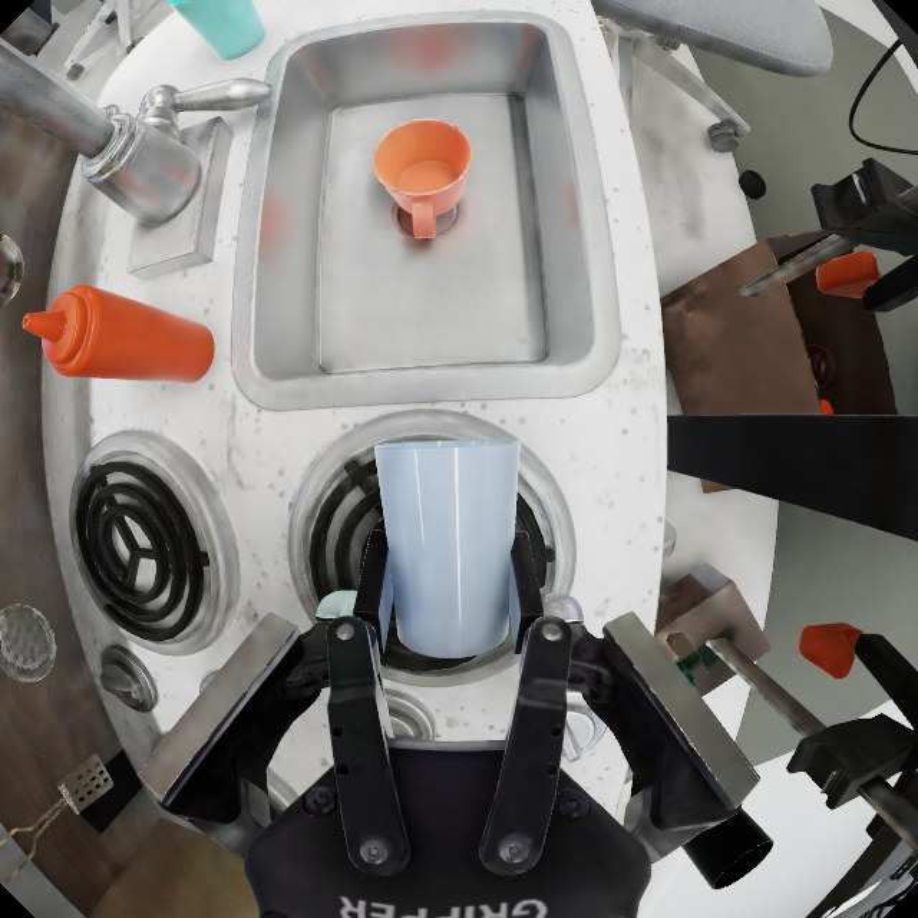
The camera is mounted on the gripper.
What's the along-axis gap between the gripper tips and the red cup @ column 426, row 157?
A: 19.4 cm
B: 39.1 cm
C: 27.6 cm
A: 19.4 cm
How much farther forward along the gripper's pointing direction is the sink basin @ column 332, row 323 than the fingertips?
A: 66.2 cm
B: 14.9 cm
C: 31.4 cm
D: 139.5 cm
B: 14.9 cm
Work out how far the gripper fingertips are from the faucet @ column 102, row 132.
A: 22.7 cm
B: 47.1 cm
A: 22.7 cm
